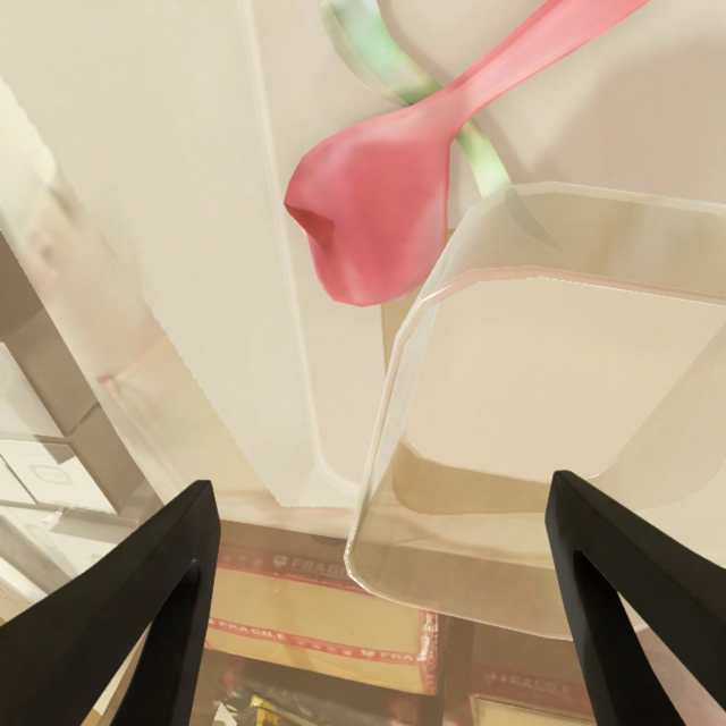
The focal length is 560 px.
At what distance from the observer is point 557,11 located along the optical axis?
0.317 ft

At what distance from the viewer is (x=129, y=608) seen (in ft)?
0.237

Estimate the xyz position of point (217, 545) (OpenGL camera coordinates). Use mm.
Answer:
(-29, -36, -111)

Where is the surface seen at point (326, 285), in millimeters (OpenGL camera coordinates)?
(-8, 18, -127)

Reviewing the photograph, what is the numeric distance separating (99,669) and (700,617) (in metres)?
0.069

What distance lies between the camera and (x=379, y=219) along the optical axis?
12.5cm

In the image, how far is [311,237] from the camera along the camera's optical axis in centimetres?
12.1

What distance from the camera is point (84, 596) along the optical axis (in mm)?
69

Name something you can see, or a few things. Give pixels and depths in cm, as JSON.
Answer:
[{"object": "red plastic spoon", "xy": [369, 229], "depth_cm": 12.5}]

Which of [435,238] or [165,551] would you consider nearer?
[165,551]

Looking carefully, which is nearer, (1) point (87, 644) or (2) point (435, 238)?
(1) point (87, 644)

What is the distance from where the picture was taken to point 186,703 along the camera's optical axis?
0.092 m

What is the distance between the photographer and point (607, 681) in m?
0.088

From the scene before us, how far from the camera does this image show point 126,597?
0.234 feet
